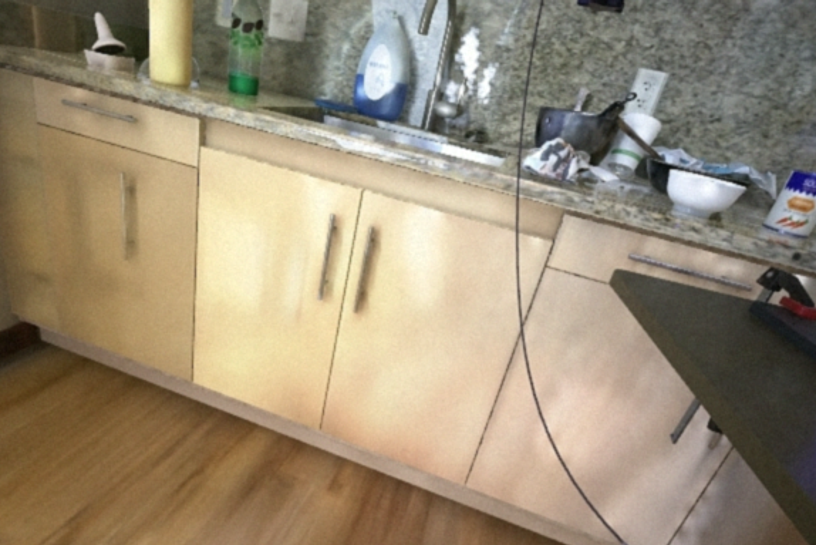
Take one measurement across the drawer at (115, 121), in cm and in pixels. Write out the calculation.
Actual span ≈ 10.6 cm
Edge pixels: (110, 142), (122, 98)
Span in the image = √((122 − 110)² + (142 − 98)²) = 46 px
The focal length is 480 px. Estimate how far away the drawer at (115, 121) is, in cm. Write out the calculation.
Distance from the camera = focal length × actual span ÷ span in the image = 480 × 10.6 ÷ 46 = 110.6 cm
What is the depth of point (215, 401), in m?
1.440
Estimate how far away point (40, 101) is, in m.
1.138
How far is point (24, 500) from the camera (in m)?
1.063
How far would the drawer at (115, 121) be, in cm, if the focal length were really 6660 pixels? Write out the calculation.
Distance from the camera = focal length × actual span ÷ span in the image = 6660 × 10.6 ÷ 46 = 1534.7 cm
